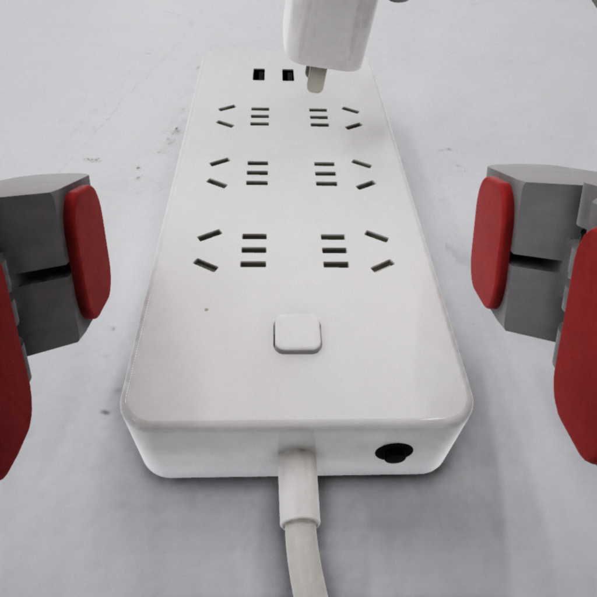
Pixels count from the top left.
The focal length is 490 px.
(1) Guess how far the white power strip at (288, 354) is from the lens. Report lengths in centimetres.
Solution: Estimated at 12.6 cm.
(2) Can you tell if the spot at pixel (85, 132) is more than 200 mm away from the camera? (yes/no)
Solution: Yes.
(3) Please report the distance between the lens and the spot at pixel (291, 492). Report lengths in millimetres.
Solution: Estimated at 114 mm.
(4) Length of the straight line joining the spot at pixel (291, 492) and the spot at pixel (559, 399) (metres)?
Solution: My estimate is 0.063 m.
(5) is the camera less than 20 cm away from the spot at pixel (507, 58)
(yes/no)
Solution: No.
